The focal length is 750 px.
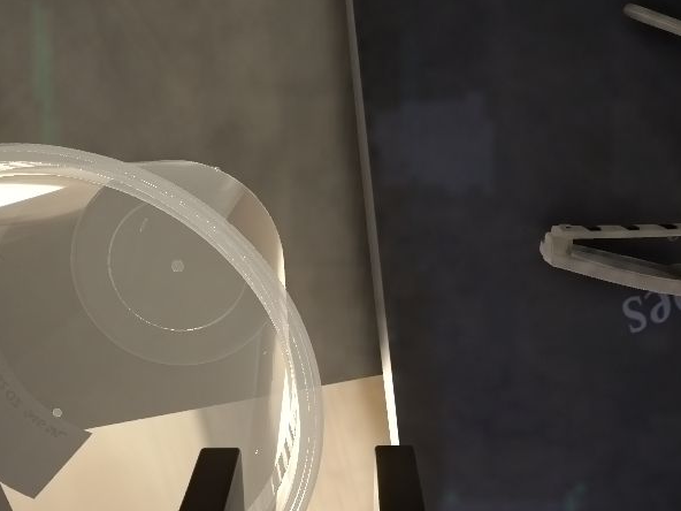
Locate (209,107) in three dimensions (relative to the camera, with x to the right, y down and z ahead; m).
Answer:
(-0.050, -0.056, 0.287)

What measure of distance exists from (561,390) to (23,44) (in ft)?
0.783

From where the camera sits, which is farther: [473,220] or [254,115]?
[254,115]

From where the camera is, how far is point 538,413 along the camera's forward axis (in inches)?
11.10

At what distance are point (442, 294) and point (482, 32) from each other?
0.299ft

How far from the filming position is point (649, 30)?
25.0cm

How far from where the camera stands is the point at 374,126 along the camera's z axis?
0.846 feet

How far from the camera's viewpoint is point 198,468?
129mm

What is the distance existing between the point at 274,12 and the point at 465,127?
0.084 m

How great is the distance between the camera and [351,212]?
0.970 ft

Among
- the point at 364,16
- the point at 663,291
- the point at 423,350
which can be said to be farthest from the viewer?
the point at 423,350

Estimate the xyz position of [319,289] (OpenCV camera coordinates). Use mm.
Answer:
(-9, 14, 303)

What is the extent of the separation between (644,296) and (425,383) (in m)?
0.086

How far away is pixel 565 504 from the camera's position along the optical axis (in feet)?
0.953

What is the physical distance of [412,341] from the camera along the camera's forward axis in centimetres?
27.5

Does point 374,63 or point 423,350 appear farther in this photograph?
point 423,350

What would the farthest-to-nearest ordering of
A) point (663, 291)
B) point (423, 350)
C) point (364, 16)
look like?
1. point (423, 350)
2. point (364, 16)
3. point (663, 291)

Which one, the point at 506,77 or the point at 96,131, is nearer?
the point at 506,77

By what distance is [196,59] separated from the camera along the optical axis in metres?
0.282

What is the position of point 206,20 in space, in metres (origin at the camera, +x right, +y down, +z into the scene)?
(-0.050, -0.087, 0.279)

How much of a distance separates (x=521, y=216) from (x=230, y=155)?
112 millimetres

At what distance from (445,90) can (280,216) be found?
0.273 feet

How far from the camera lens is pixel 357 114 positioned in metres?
0.282
